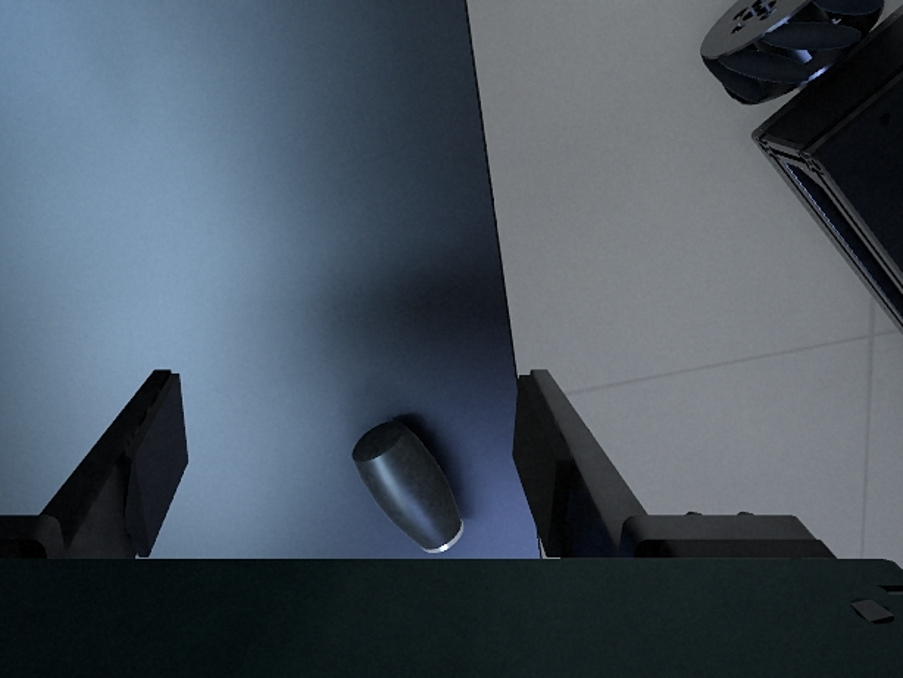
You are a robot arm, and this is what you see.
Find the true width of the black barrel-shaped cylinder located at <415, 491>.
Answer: 2.6 cm
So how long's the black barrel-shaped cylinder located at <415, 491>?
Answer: 5.2 cm
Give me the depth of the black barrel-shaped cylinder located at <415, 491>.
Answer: 27.0 cm
